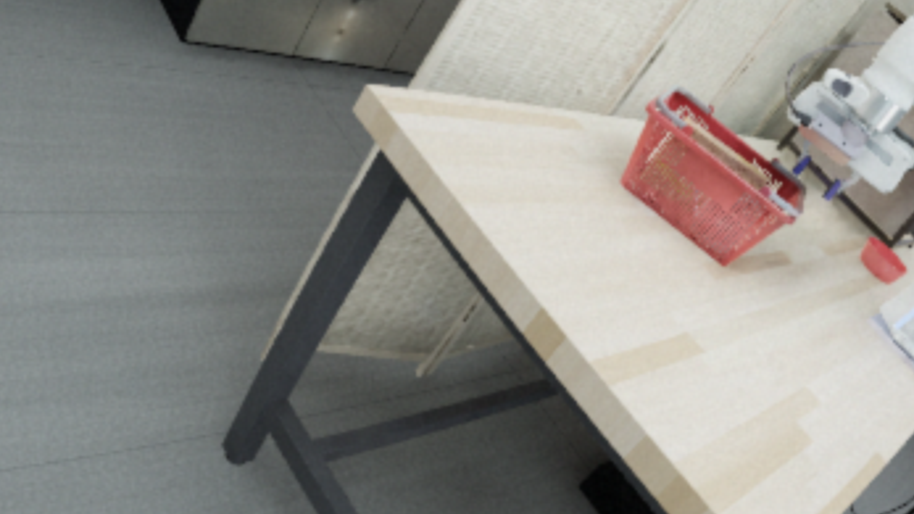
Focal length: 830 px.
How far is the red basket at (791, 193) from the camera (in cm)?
121.5
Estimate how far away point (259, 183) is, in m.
2.059
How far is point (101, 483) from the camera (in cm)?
116.8
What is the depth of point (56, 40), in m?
1.956
